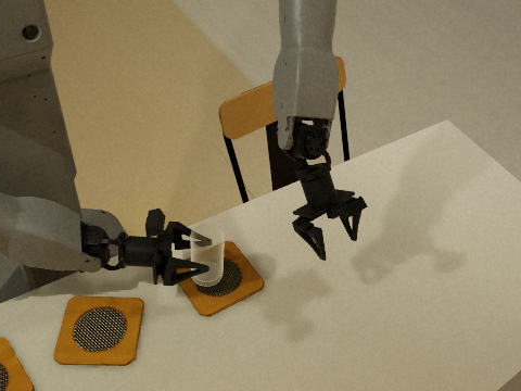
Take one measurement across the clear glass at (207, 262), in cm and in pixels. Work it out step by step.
True size ≈ 12.8 cm
Edge pixels: (207, 222), (207, 286)
Size in the image = 286 − 222 = 64 px
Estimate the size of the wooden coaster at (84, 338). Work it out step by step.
True size ≈ 14.7 cm
Edge pixels: (59, 329), (139, 332)
Size in the image = √((139 − 59)² + (332 − 329)²) = 80 px
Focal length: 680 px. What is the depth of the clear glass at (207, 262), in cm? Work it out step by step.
Distance = focal length × true size / size in the image = 680 × 12.8 / 64 = 136.0 cm
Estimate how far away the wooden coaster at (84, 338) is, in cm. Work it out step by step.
Distance = focal length × true size / size in the image = 680 × 14.7 / 80 = 125.0 cm
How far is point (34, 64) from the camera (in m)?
1.14
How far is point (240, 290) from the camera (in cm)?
135.4
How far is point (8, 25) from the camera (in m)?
1.03
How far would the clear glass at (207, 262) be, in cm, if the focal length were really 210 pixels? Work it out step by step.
Distance = focal length × true size / size in the image = 210 × 12.8 / 64 = 42.0 cm
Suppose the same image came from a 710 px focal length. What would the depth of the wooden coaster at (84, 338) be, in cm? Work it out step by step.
Distance = focal length × true size / size in the image = 710 × 14.7 / 80 = 130.5 cm
